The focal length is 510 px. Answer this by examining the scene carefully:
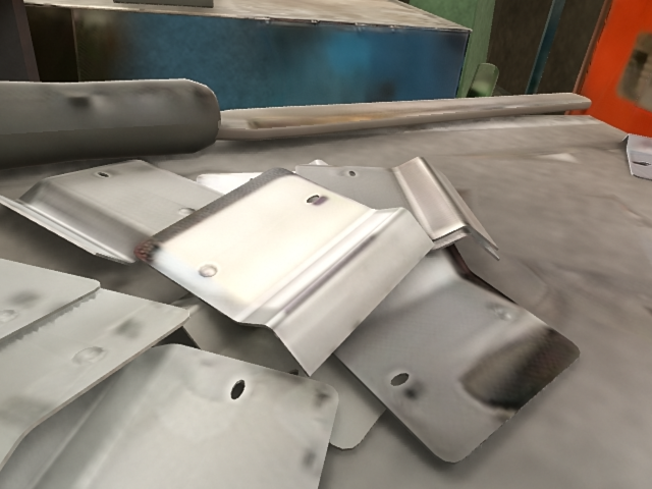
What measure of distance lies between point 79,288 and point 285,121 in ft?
0.441

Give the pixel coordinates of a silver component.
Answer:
(352,245)

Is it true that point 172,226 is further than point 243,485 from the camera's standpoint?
Yes

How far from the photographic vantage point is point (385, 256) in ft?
0.454

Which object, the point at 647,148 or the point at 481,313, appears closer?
the point at 481,313

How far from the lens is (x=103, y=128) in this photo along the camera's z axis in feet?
0.636

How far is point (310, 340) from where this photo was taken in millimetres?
115

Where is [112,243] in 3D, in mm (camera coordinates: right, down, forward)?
(-65, 0, 158)

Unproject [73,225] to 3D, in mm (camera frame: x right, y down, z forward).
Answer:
(-80, -6, 166)

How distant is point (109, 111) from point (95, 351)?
0.122 metres

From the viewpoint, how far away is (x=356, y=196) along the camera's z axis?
0.177m

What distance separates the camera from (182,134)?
8.28 inches

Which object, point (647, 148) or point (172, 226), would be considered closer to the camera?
point (172, 226)

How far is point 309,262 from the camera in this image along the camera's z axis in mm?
137

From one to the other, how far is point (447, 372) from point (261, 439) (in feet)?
0.155

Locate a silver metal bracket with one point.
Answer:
[98, 224]

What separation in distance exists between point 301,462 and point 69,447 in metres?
0.044

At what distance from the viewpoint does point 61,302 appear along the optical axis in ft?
0.392

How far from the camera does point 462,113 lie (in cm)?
29.3
